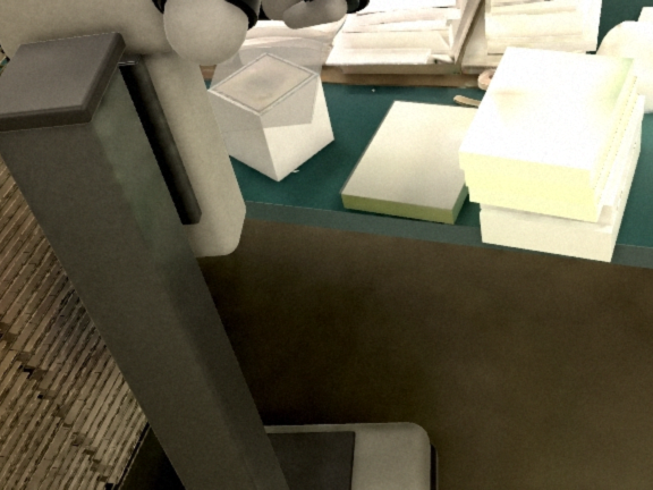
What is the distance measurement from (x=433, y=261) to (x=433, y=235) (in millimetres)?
997

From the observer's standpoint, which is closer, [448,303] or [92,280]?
[92,280]

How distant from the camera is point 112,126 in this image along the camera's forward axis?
81.8 centimetres

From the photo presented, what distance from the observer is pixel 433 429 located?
190.1 cm

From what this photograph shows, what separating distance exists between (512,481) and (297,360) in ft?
1.94

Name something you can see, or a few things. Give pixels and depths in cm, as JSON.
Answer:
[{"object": "white rectangular block", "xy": [599, 241], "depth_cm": 112.3}, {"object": "flat square slab", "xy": [424, 136], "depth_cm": 135.3}]

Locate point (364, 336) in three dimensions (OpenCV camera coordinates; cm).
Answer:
(9.2, 22.0, 212.5)

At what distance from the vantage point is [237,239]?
1070mm

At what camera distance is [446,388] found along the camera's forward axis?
197.2 centimetres

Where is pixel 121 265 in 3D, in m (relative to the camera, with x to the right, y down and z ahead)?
(-0.209, 0.021, 0.897)

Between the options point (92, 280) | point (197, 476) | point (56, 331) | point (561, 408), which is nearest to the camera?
point (92, 280)

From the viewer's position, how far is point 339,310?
2202mm

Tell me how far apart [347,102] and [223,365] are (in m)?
0.60

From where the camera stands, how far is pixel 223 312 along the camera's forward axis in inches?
89.44

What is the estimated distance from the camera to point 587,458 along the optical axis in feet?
5.85

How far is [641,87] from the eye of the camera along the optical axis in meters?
1.36

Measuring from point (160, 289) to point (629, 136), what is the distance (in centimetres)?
66.1

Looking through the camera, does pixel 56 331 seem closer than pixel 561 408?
Yes
